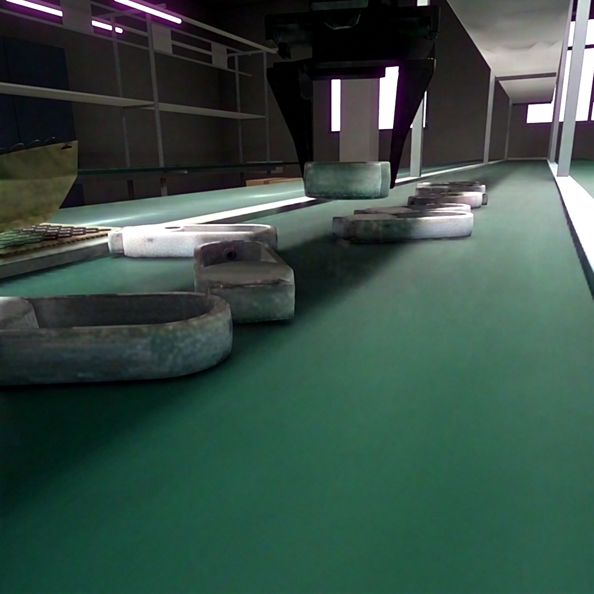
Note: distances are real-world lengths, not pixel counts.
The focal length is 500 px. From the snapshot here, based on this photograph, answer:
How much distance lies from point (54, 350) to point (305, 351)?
0.320 feet

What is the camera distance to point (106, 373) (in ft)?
0.603

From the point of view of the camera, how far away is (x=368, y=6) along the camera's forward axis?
0.279m

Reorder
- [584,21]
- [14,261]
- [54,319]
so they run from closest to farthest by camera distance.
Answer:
[54,319] → [14,261] → [584,21]

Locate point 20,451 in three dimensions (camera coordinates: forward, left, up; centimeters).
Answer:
(14.3, 8.0, -4.5)

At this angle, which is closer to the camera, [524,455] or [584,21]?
[524,455]

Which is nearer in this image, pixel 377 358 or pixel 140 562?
pixel 140 562

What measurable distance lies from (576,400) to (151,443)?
0.453ft

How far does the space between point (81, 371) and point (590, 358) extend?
0.198 metres

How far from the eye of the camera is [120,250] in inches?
16.76

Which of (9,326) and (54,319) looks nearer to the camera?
(9,326)

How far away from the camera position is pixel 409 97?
0.967 feet

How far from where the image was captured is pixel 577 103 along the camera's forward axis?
134.1cm

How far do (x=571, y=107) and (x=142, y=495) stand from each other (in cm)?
156.0

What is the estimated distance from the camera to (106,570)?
0.332ft

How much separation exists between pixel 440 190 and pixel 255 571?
0.861 metres

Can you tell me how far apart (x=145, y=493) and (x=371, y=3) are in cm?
26.9

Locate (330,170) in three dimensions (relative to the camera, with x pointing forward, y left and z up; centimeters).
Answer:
(27.9, -1.9, 7.1)

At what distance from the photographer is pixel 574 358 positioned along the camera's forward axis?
201 millimetres

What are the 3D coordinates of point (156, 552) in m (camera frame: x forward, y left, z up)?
(0.106, 0.030, -0.054)

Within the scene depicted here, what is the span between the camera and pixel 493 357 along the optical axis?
203 mm

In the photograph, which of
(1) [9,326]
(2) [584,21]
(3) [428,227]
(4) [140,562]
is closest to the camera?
(4) [140,562]

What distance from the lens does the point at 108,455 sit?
14.1 cm
